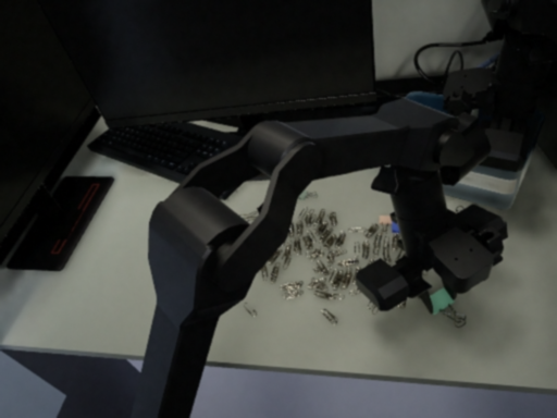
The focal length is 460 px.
From the spot at pixel (x=231, y=286) to the mint green binder clip at (x=436, y=297) it is 37.9 centimeters.
From the lens, the mint green binder clip at (x=436, y=297) is about 59.8 centimeters away.
Of the two, the spot at pixel (x=429, y=121) and the spot at pixel (x=67, y=225), the farther is the spot at pixel (x=67, y=225).
The depth gap between the spot at pixel (x=231, y=286) and the farther spot at pixel (x=449, y=81) is 30.9 centimeters.
Measured in 3D, the distance from the spot at pixel (x=351, y=10) to the spot at pixel (x=3, y=117) is 55.6 centimeters.
